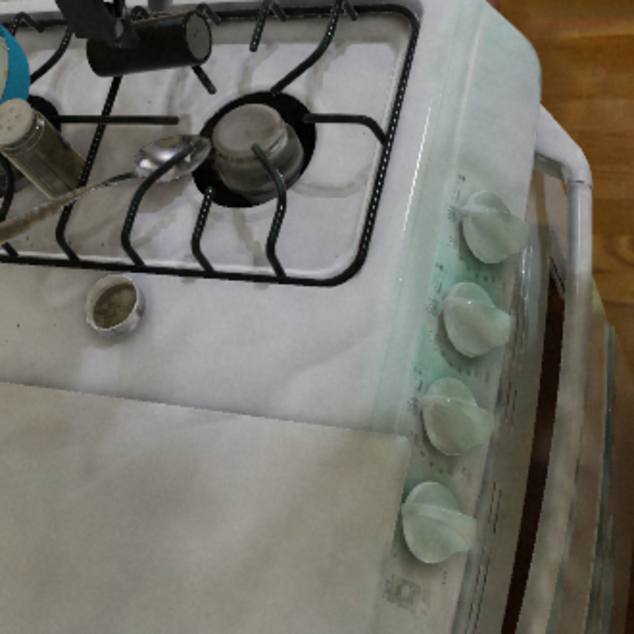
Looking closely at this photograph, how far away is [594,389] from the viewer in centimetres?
129.4

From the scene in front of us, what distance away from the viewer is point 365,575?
724 mm

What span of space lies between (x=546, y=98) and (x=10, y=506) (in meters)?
1.319

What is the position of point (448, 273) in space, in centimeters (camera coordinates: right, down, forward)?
(8.9, -3.0, 85.9)

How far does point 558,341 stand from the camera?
1.156 meters

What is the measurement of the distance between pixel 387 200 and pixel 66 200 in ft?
0.784

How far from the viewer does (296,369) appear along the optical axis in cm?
81.2

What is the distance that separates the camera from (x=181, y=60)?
0.890 meters

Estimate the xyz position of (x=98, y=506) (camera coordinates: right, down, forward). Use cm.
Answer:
(-14.3, 12.4, 80.1)

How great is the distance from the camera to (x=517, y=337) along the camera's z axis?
952 millimetres

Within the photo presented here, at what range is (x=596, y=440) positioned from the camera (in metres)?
1.306

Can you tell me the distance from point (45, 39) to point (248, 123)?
0.239 meters

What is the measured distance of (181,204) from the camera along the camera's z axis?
93.1 centimetres

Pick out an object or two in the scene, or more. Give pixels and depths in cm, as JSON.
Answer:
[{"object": "knob", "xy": [467, 425], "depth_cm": 81.6}]

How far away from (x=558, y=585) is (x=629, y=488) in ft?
1.183
